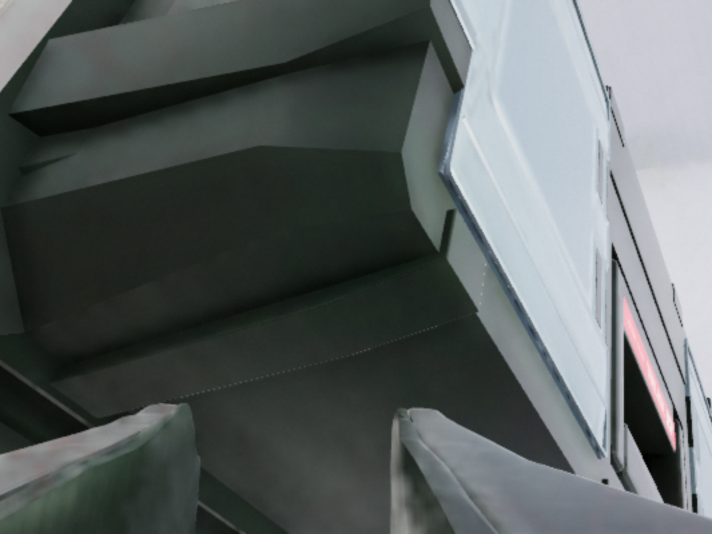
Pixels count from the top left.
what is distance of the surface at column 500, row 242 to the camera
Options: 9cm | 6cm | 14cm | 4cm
14cm
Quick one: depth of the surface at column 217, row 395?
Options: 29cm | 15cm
15cm
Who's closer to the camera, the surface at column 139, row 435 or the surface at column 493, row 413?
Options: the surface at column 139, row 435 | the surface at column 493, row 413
the surface at column 139, row 435
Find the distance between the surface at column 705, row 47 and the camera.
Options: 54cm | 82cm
54cm
